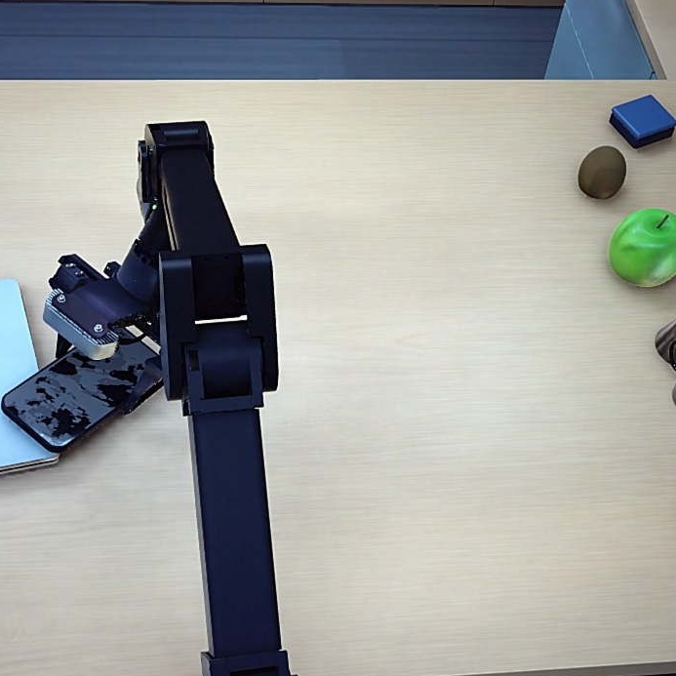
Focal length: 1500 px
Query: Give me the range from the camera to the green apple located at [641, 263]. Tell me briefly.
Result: The depth is 160 centimeters.
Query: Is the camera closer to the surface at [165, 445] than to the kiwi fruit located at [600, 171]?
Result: Yes.
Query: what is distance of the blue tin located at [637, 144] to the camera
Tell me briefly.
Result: Maybe 177 centimeters.
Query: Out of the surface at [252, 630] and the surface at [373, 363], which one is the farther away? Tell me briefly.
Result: The surface at [373, 363] is more distant.
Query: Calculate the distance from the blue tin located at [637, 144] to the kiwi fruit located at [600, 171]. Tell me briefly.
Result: 11 centimeters or so.
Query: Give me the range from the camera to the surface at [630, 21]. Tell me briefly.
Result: 222 centimeters, roughly.
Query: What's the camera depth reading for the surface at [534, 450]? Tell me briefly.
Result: I'd estimate 148 centimeters.
